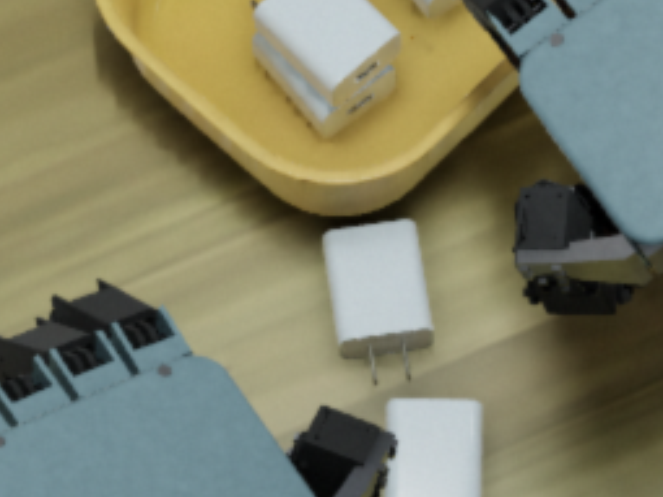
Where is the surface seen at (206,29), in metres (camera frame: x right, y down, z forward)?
(-0.049, -0.086, 1.838)

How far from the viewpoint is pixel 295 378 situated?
178.7 cm

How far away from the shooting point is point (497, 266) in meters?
1.801

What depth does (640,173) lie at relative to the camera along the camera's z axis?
1571 millimetres

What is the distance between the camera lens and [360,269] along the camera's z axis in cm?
177.8

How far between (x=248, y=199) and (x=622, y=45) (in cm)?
26.5

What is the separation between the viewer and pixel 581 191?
5.229ft

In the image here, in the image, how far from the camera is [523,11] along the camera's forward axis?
1624mm

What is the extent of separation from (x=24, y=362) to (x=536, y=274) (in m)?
0.208

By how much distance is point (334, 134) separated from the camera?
1819 millimetres

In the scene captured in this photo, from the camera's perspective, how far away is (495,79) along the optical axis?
5.772 ft

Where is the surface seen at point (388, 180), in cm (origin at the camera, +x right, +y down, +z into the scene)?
(2.2, -2.6, 177.1)

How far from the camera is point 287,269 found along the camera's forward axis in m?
1.804

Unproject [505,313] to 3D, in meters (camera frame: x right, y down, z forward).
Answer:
(0.067, 0.025, 1.794)
